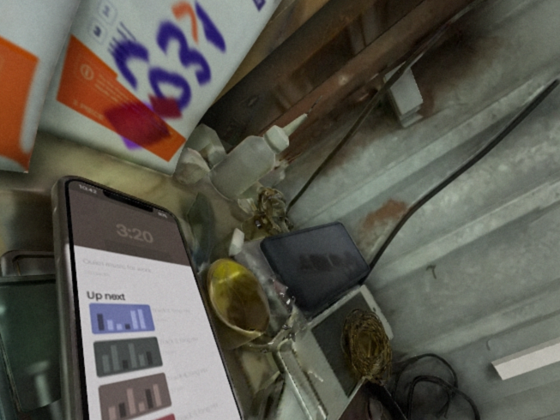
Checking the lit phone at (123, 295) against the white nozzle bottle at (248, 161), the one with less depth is the lit phone.
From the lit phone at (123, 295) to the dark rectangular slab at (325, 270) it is 0.196 meters.
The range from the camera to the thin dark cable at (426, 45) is 0.269 meters.
